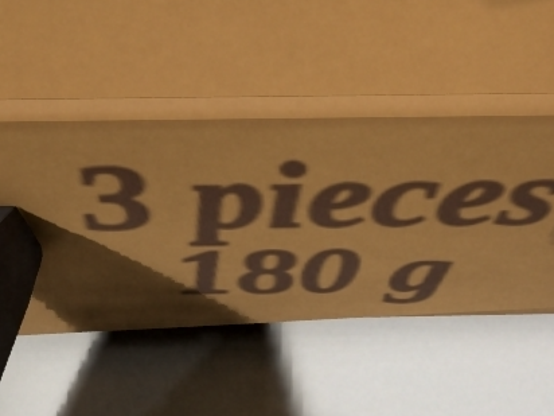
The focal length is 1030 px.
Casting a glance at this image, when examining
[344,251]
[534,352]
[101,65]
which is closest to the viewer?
[101,65]

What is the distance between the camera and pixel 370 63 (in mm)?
82

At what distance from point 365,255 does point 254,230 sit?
0.041 feet

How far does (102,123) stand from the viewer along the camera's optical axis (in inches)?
3.24

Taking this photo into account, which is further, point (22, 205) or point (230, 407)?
point (230, 407)

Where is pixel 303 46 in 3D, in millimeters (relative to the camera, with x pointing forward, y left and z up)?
(83, -2, 13)

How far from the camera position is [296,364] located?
0.412 ft

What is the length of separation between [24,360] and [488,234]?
0.060m

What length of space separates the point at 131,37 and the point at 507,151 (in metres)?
0.033

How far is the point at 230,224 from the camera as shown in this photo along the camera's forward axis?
0.323 feet

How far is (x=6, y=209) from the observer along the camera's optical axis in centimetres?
9.5

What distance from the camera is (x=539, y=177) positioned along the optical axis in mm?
90

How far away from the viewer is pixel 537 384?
123 millimetres

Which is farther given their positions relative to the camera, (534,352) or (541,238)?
(534,352)

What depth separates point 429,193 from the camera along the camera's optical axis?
0.093 metres

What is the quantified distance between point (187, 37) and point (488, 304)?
0.052 meters

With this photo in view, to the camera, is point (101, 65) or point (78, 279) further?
point (78, 279)

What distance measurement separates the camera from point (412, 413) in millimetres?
122

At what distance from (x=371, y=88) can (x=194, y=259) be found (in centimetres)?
3.3

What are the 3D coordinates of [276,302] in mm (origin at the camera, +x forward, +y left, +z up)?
(116, 0, -11)

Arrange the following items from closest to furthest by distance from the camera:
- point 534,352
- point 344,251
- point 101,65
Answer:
1. point 101,65
2. point 344,251
3. point 534,352

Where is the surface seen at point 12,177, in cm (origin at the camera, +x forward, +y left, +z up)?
(9.0, 2.3, 0.3)

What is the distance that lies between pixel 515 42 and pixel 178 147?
0.029m
